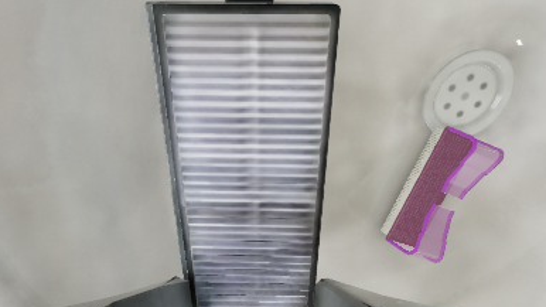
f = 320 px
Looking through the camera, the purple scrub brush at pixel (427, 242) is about 18 cm away.
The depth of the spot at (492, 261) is 23 cm.
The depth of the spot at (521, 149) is 21 cm.
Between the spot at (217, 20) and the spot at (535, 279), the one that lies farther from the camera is the spot at (535, 279).
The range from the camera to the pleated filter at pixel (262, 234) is 9 cm.
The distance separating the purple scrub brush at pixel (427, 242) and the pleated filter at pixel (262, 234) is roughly 13 cm.
